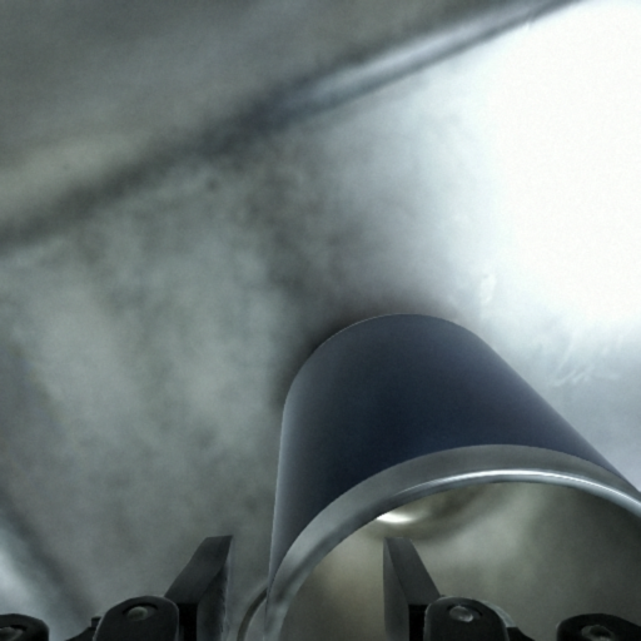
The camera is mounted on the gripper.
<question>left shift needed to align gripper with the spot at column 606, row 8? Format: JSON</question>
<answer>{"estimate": false}</answer>
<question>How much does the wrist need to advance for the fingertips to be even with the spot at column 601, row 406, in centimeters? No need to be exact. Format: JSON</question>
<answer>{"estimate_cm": 7}</answer>
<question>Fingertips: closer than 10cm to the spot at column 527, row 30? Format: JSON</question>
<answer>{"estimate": false}</answer>
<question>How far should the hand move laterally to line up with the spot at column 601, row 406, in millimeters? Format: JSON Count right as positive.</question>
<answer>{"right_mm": 116}</answer>
